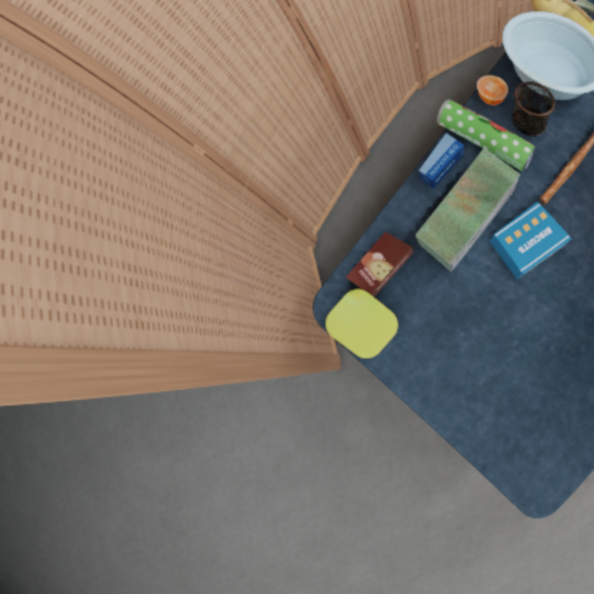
1. Can you tell how far the light blue basin near column 527, row 36 is from the camera? Use m. Roughly is fine. Answer in a sentence.
Along the camera's viewing axis, the light blue basin near column 527, row 36 is 0.78m out.
2. Camera distance of the brown snack box near column 389, row 262? Use m. Roughly is fine. Answer in a sentence.
The brown snack box near column 389, row 262 has a depth from the camera of 0.83m.
3. Length of the straight line joining the brown snack box near column 389, row 262 and the blue snack box near column 543, row 237? Use m. Roughly is fine. Answer in a sentence.
The brown snack box near column 389, row 262 and the blue snack box near column 543, row 237 are 0.34m apart.
4. Identify whichever of the spot at column 301, row 329 and the green chips can near column 486, row 133 lies farther from the camera. Answer in a sentence.
When the spot at column 301, row 329 and the green chips can near column 486, row 133 are compared by camera distance, the farther is the spot at column 301, row 329.
5. In this picture, how far from the camera is the blue snack box near column 543, row 237? Use m. Roughly is fine. Answer in a sentence.
Relative to the camera, the blue snack box near column 543, row 237 sits at a depth of 0.72m.
6. Say the depth of the spot at column 396, row 247. Use m. Roughly is fine. Answer in a sentence.
The image puts the spot at column 396, row 247 at a depth of 0.83m.
